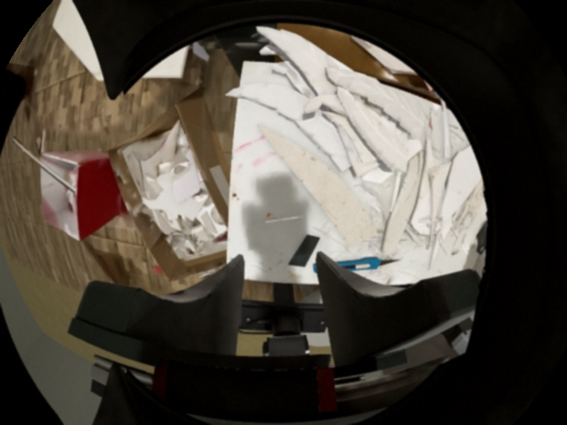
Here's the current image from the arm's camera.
The image puts the spot at pixel (322, 278) at a depth of 0.132 m.
The distance from the camera to the spot at pixel (43, 181) is 0.495 m.
The depth at the large white offcut at pixel (459, 191) is 0.378 m.
The distance from the white scraps at pixel (146, 150) to the spot at pixel (243, 88) is 0.527 m.
The 3D distance between the large white offcut at pixel (459, 191) and the spot at pixel (180, 173) comes to 0.791 m.
In this image, the depth of the white scraps at pixel (146, 150) is roughly 0.636 m.
As the crow flies, the long beige foam offcut at pixel (332, 202) to the red bin at pixel (71, 188) is 0.917 m.
